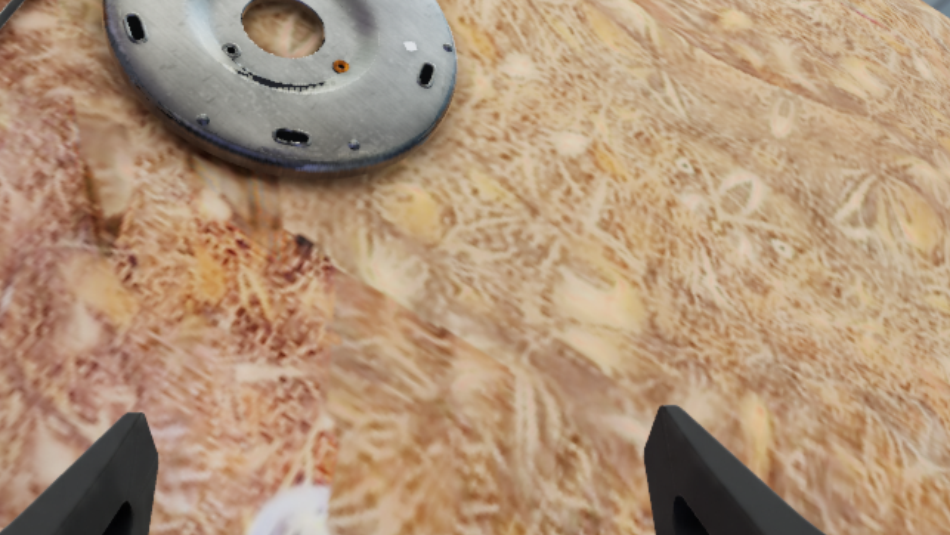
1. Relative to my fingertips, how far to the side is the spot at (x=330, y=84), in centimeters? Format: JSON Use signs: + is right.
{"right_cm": -2.9}
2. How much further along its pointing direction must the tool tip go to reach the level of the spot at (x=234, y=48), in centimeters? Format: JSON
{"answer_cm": 23.6}
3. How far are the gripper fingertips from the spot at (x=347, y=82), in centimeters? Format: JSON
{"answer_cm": 23.6}
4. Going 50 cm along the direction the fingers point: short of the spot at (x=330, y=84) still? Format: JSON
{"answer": false}
